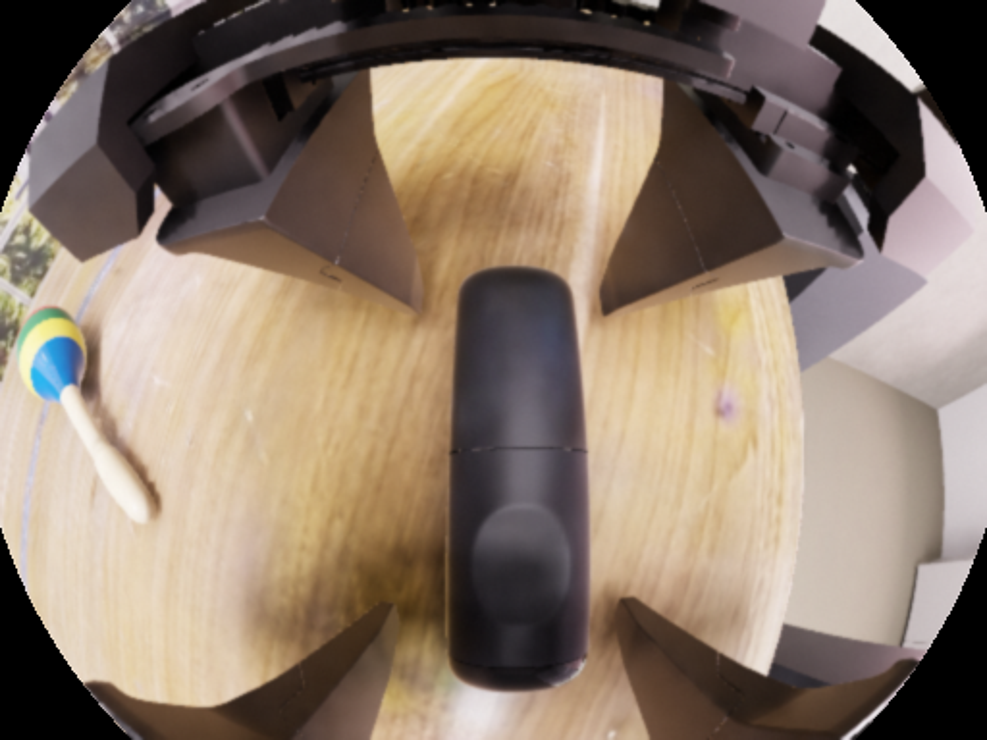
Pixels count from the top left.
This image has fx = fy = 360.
- Does the ray from the fingers go within 2 cm of the point at (498,509)?
(A) Yes
(B) No
- B
- Does the ray from the fingers go within 3 cm of the point at (536,380)?
(A) No
(B) Yes
- A
- Does the ray from the fingers go within 2 cm of the point at (369,521)?
(A) No
(B) Yes
- A
- fingertips to the maraca near (130,490), full move in tool frame pls
(A) left by 16 cm; up by 2 cm; forward by 1 cm
(B) right by 16 cm; up by 2 cm; forward by 1 cm
- A
- Along the viewing direction, how far away is the point at (369,521)?
(A) 10 cm
(B) 16 cm
- A
